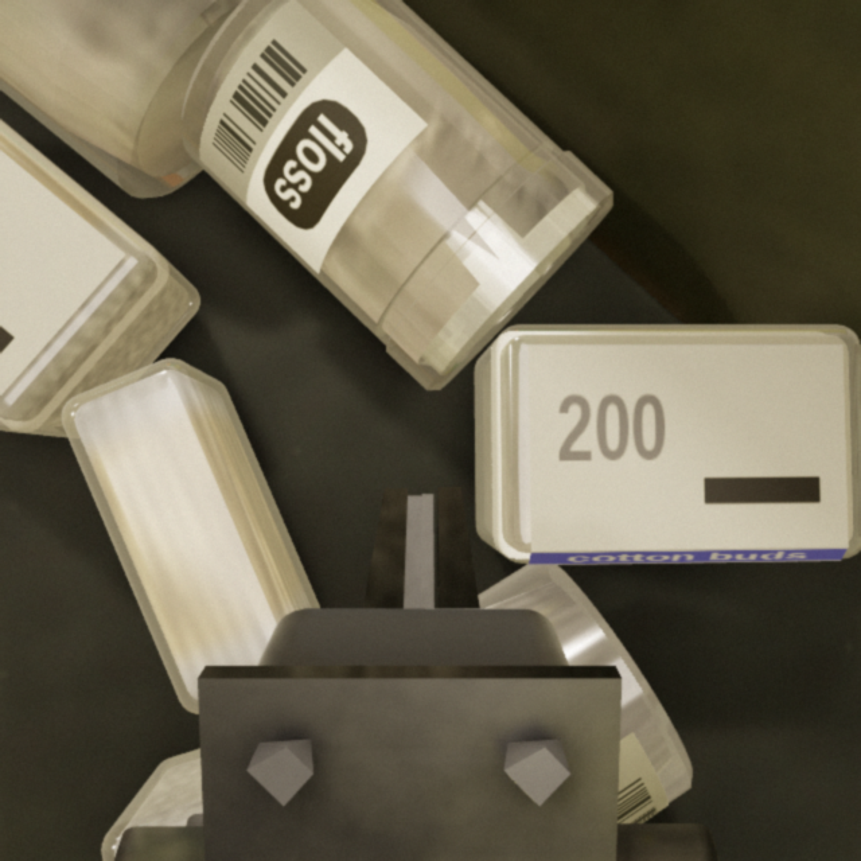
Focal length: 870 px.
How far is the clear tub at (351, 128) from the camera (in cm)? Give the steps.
Actual size ≈ 6.3 cm
Edge pixels: (227, 17), (451, 226)
Apparent size = √((451 - 227)² + (226 - 17)²) = 306 px
Distance = focal length × actual size / apparent size = 870 × 6.3 / 306 = 17.9 cm
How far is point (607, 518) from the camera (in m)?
0.18
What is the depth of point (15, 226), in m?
0.18
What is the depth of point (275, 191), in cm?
18.8
